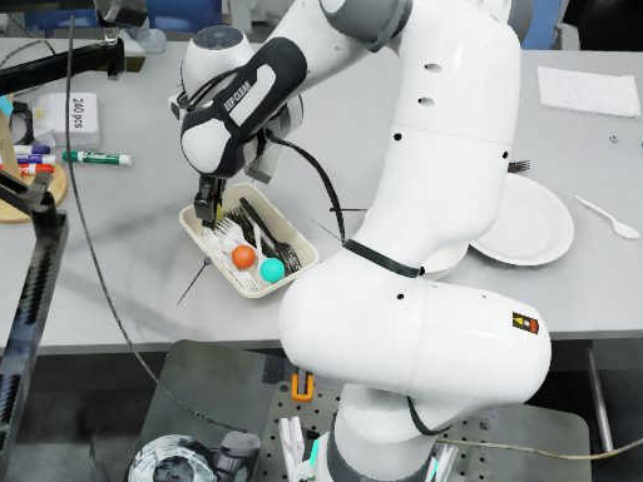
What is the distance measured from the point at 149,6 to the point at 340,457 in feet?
5.093

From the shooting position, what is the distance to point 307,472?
1049mm

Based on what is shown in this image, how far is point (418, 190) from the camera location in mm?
729

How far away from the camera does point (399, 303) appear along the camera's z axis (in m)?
0.748

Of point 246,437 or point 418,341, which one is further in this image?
point 246,437

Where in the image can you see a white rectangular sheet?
(553, 95)

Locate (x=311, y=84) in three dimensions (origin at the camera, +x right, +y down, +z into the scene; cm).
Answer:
(-1.1, -18.2, 98.0)

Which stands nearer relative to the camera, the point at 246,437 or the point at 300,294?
the point at 300,294

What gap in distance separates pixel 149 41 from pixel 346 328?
1196 millimetres

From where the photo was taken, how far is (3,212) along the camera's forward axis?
1.425 meters

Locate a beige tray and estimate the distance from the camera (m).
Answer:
(271, 213), 1.447 m

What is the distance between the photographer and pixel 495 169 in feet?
2.407

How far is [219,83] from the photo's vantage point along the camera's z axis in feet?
3.752

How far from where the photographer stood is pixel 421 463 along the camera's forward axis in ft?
3.012

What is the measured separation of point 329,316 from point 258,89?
1.137 feet

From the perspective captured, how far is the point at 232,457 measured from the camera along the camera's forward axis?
42.28 inches

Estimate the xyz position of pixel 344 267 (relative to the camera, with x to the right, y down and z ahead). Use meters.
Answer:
(0.021, 0.024, 0.762)

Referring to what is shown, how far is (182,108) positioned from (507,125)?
0.601m

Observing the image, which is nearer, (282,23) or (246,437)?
(282,23)
